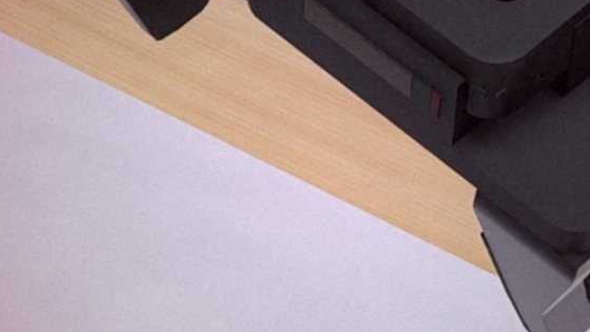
Figure out whether the surface at (x=367, y=77) or the surface at (x=96, y=73) is nearer the camera.
Looking at the surface at (x=96, y=73) and the surface at (x=367, y=77), what sits nearer the lens is the surface at (x=367, y=77).

Of the surface at (x=368, y=132) and the surface at (x=549, y=147), which has the smaller depth?
In this photo, of the surface at (x=368, y=132) and the surface at (x=549, y=147), the one closer to the camera is the surface at (x=549, y=147).

Which is the more faraway one, the surface at (x=489, y=218) or the surface at (x=105, y=21)?
Of the surface at (x=489, y=218) and the surface at (x=105, y=21), the one sitting further away is the surface at (x=105, y=21).

What distance is there between the surface at (x=368, y=132) and the surface at (x=105, y=21)?
In the real scene, the surface at (x=368, y=132) and the surface at (x=105, y=21) are separated by 9.0 cm, point to point.

The surface at (x=549, y=147) from the surface at (x=540, y=68), distance?
The real-world distance between the surface at (x=549, y=147) and the surface at (x=540, y=68) is approximately 1.4 cm.

What distance is the surface at (x=540, y=68) from the camera at?
The estimated depth of the surface at (x=540, y=68) from the camera is 43.1 cm.

